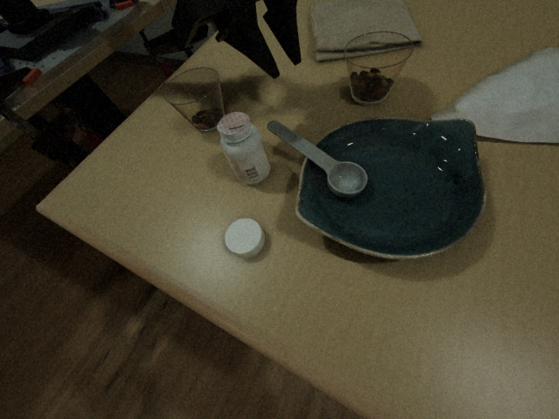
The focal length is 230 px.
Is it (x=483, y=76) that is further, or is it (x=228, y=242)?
(x=483, y=76)

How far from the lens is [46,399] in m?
0.946

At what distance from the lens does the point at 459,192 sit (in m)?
0.246

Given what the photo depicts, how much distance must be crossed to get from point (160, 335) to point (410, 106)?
45.93 inches

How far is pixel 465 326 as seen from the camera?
0.207 metres

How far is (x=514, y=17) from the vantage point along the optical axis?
1.307 ft

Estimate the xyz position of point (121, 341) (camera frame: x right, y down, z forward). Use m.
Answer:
(-0.673, 0.559, 1.004)

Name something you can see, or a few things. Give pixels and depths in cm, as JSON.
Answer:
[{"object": "clear cup", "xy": [184, 90], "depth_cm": 37.8}, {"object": "white bottle cap", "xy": [252, 235], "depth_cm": 26.4}, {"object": "grey spoon", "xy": [341, 176], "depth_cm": 28.2}]

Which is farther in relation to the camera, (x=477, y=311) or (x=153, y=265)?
(x=153, y=265)

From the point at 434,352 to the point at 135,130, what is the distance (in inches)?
20.94

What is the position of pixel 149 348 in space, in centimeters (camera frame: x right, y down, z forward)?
(-53.3, 57.0, 97.1)

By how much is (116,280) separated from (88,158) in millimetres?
969

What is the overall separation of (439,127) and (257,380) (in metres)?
0.963

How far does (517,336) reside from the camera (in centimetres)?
19.8

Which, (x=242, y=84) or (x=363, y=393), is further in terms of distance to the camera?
(x=242, y=84)

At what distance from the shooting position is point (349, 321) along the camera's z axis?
0.224 metres

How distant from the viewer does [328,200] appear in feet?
0.900

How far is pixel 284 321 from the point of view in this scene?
0.233 m
